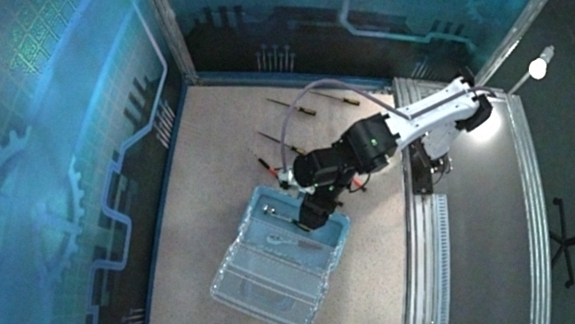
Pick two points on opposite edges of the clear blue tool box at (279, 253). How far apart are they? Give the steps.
True size ≈ 24.2 cm
Edges: (237, 235), (328, 275)
Size in the image = √((328 - 237)² + (275 - 235)²) = 99 px
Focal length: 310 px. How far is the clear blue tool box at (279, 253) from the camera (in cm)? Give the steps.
Depth = focal length × true size / size in the image = 310 × 24.2 / 99 = 75.8 cm
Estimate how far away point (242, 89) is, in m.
1.029
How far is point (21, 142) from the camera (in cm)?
37.7
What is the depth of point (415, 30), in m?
0.780
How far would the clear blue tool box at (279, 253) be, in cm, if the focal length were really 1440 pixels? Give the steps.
Depth = focal length × true size / size in the image = 1440 × 24.2 / 99 = 352.0 cm
